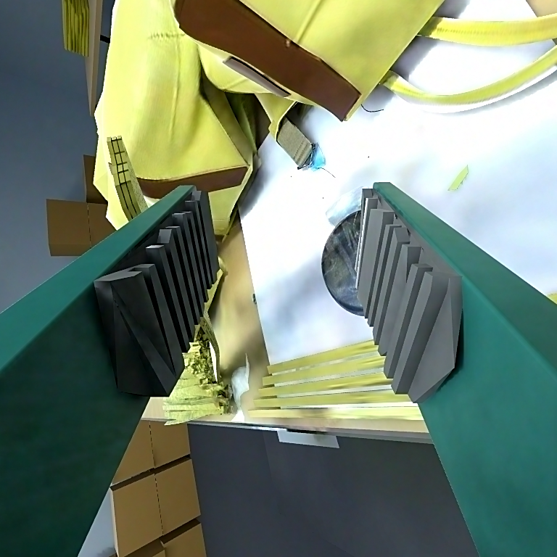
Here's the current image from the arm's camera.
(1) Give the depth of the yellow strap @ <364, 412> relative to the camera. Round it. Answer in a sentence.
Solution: It's roughly 36 cm from the lens.
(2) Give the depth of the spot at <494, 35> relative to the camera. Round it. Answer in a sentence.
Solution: It's roughly 21 cm from the lens.
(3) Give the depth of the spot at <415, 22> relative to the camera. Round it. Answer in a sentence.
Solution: It's roughly 25 cm from the lens.
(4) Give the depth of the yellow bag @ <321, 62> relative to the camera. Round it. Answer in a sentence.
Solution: It's roughly 25 cm from the lens.
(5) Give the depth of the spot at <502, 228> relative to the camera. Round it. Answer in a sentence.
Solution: It's roughly 24 cm from the lens.
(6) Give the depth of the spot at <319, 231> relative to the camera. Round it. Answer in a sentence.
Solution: It's roughly 41 cm from the lens.
